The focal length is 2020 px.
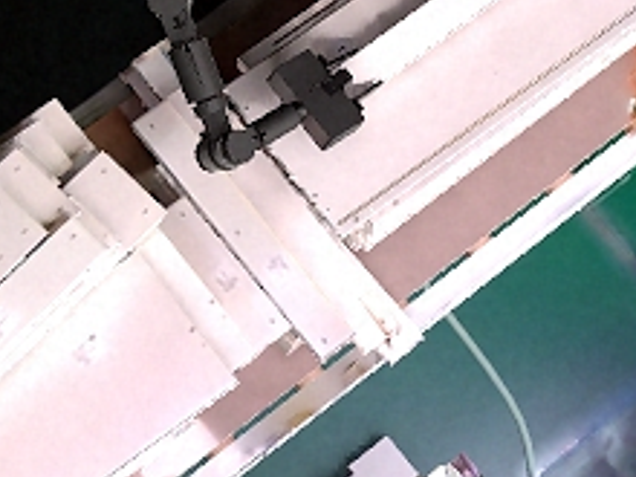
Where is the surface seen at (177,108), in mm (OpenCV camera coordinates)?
(-250, -232, 3615)

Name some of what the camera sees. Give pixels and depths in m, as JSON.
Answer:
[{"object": "large white panel", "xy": [119, 394], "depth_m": 3.233}]

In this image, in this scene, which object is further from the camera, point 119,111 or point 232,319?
point 119,111

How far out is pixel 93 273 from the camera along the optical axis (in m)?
3.265

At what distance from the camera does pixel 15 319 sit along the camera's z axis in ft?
10.397

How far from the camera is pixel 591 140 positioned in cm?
381.7

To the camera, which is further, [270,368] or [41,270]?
[270,368]

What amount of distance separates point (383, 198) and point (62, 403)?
668 millimetres

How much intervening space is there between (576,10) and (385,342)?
68.4cm

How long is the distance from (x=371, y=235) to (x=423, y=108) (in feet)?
0.784

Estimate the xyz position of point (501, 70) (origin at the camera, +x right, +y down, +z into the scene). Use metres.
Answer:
(0.323, -0.295, 3.572)

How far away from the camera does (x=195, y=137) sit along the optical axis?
3548 millimetres

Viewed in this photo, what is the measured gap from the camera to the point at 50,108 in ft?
11.059

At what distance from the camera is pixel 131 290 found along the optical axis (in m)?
3.285

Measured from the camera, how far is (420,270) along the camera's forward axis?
3694 millimetres

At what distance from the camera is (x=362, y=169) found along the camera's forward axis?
11.422 ft

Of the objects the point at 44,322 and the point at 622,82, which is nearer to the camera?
the point at 44,322

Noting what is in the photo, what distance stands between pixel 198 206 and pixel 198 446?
1.382 feet
